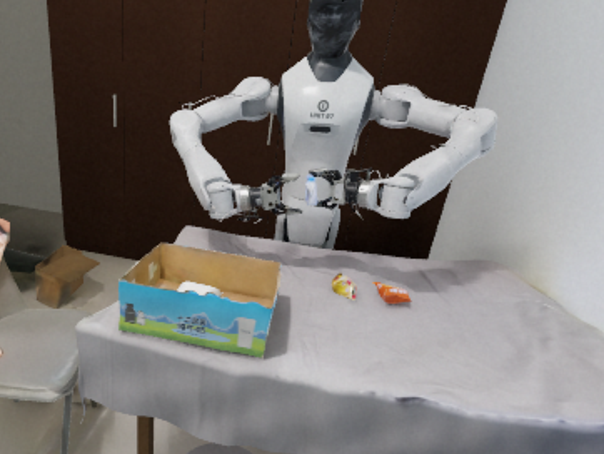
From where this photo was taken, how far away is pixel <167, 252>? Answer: 104.9 cm
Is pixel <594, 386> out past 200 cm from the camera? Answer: No
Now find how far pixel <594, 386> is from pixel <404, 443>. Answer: 40.1 cm
